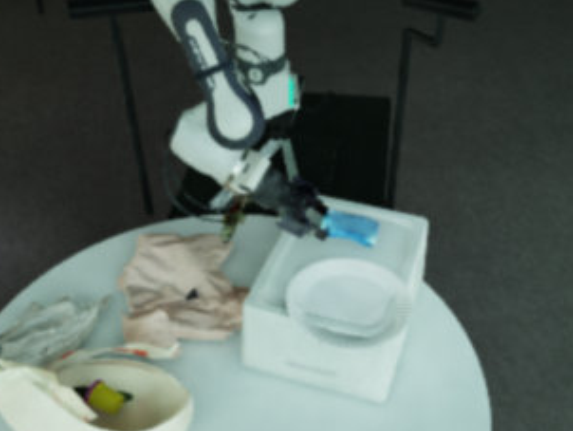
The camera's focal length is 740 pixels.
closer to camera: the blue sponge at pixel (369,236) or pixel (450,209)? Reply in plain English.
Between the blue sponge at pixel (369,236) and pixel (450,209), the lens is nearest to the blue sponge at pixel (369,236).

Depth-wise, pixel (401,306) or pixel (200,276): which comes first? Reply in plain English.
Pixel (401,306) and pixel (200,276) differ in depth, and the closer of them is pixel (401,306).

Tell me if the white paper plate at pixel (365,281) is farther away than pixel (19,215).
No.

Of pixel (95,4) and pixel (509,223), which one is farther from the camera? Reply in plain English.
Of pixel (509,223) and pixel (95,4), the more remote from the camera is pixel (509,223).

